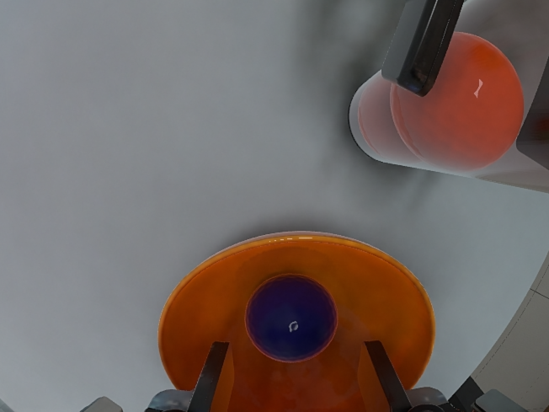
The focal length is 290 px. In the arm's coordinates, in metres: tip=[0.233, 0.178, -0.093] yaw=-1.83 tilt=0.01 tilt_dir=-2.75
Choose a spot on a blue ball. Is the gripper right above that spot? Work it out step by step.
Blue ball: pixel (274, 316)
Where the gripper would land: (296, 351)
Gap right in the picture ≈ -0.009 m
Gap up in the picture ≈ 0.014 m
Picture right, in the arm's axes = (cos(yaw), sin(yaw)) = (cos(-1.83), sin(-1.83)) = (-0.256, -0.967)
Picture up, in the arm's axes = (-sin(yaw), cos(yaw)) = (0.967, -0.256)
Move = gap right * picture right + gap up * picture up = -0.009 * (-0.256, -0.967) + 0.014 * (0.967, -0.256) = (0.016, 0.005) m
Goal = tip + move = (0.233, 0.178) + (0.016, 0.005) = (0.249, 0.183) m
Length of the move = sqrt(0.016^2 + 0.005^2) = 0.017 m
Lined up (within 0.02 m)? 0.017 < 0.02, so yes
